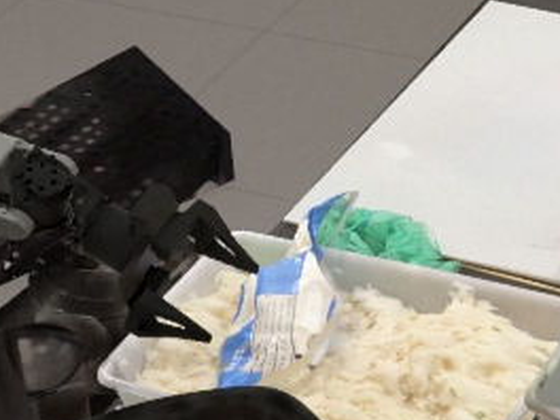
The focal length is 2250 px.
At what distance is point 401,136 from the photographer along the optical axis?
2765mm

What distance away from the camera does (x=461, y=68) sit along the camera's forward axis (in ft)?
9.513

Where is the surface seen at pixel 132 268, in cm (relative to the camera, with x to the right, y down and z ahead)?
(-14.0, 5.6, 215.3)

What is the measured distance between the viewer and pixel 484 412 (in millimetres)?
2224

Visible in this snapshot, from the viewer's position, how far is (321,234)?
96.42 inches

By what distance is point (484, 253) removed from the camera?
2.530m

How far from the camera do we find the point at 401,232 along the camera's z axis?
2523 millimetres

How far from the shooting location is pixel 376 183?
8.783 ft

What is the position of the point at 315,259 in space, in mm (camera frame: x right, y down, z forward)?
(38, 54, 2416)

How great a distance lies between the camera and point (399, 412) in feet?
7.397

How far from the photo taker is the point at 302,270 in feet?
7.875
